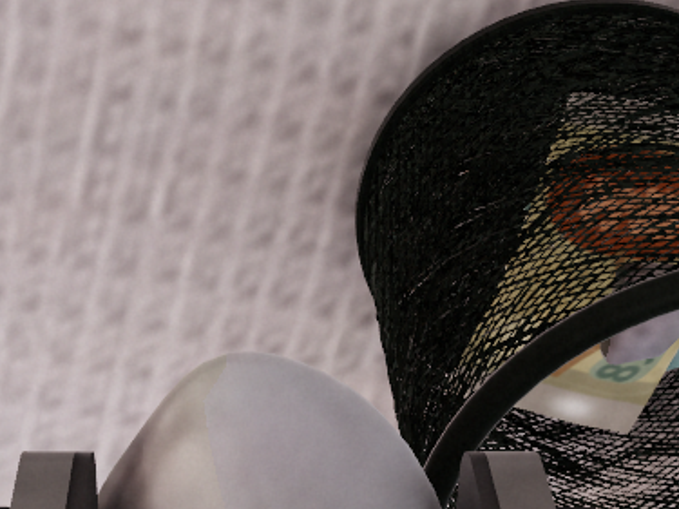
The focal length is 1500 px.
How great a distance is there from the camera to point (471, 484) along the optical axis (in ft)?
0.465

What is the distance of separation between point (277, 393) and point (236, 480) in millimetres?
11

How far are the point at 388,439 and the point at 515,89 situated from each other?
4.37 inches

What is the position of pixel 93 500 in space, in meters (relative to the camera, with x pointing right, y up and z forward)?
(-0.024, -0.024, 0.143)

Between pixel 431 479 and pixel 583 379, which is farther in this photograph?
pixel 583 379

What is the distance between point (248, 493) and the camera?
0.442 ft

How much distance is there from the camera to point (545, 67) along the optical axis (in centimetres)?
24.8

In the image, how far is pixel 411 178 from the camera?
253 millimetres

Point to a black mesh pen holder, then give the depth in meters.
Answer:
(431,229), 0.237 meters

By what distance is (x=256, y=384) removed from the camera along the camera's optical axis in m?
0.143

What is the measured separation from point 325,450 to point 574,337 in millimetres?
54

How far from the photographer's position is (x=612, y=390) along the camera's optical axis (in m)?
0.277

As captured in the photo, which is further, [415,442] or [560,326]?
[415,442]

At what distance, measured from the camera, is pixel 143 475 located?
0.141 meters

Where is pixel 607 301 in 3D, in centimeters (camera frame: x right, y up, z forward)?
(3.2, -0.6, 18.4)

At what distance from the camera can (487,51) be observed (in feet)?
0.861

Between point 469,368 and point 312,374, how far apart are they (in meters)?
0.058

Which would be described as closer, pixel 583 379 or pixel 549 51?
pixel 549 51
